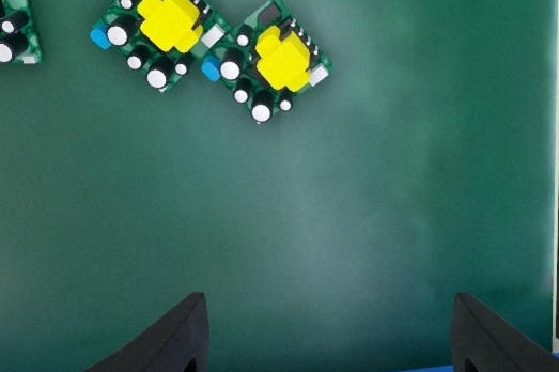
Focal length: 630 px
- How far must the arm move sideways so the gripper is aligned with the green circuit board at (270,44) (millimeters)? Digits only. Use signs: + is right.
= -19
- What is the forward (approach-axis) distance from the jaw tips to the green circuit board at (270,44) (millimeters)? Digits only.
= 91
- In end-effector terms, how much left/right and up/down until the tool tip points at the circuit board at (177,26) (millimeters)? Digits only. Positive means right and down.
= [-47, -41]
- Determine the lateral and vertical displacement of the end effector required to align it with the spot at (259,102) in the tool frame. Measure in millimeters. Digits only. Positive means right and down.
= [-24, -14]
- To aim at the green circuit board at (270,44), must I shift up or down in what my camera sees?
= up
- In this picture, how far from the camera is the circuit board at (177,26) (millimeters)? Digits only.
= 196
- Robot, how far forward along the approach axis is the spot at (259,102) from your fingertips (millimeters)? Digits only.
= 96
